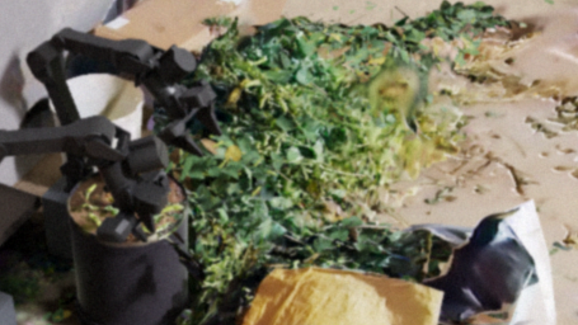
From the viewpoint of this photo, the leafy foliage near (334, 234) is 2.09 metres away.
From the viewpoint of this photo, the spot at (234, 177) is 2.36 metres away.
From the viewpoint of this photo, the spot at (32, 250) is 2.37 metres away.
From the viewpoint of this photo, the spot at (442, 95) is 3.06 metres away.
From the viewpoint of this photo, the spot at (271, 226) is 2.22 metres away.
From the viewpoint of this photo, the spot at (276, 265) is 1.96 metres away.
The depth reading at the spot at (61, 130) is 1.69 metres.
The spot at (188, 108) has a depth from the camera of 1.99 metres.
